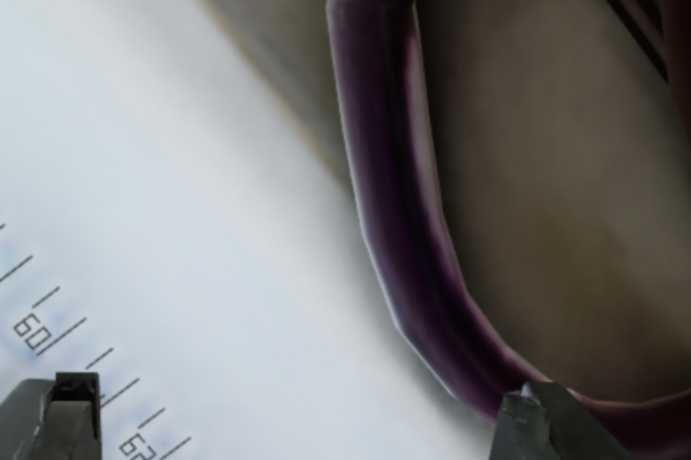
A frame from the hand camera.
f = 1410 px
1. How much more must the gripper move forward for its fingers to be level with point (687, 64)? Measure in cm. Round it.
7 centimetres
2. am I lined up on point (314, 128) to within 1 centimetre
Nope
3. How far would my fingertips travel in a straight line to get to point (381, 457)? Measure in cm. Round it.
8 centimetres
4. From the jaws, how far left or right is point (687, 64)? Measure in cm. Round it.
4 centimetres to the right
